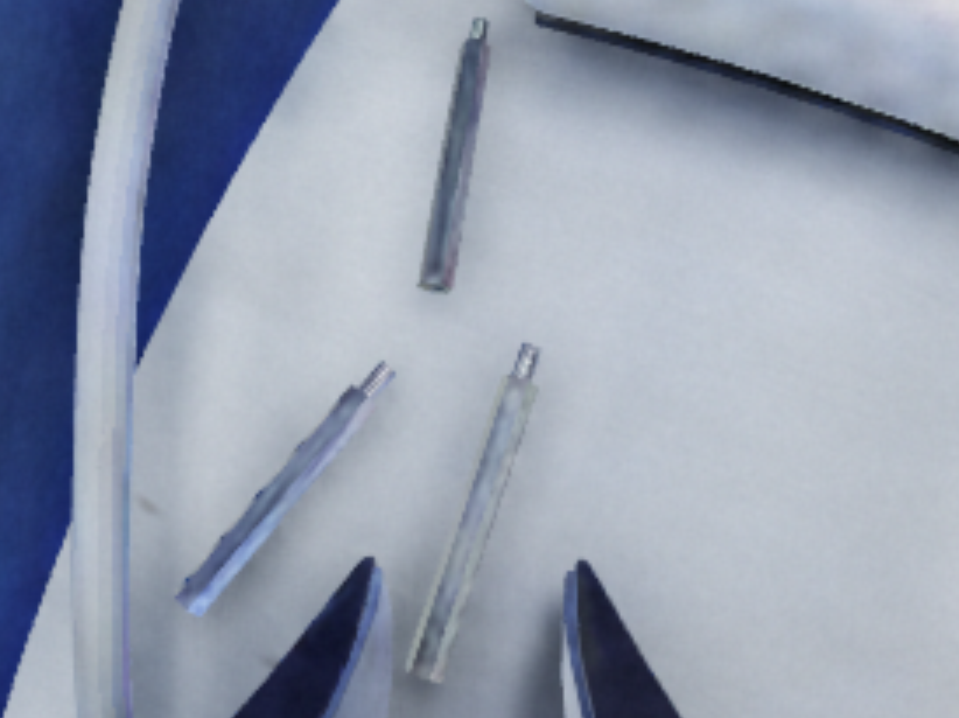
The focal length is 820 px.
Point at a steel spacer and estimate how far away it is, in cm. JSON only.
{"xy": [456, 593], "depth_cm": 10.5}
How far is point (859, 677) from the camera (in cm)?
10.4
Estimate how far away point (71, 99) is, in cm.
9.0
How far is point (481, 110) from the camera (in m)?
0.13
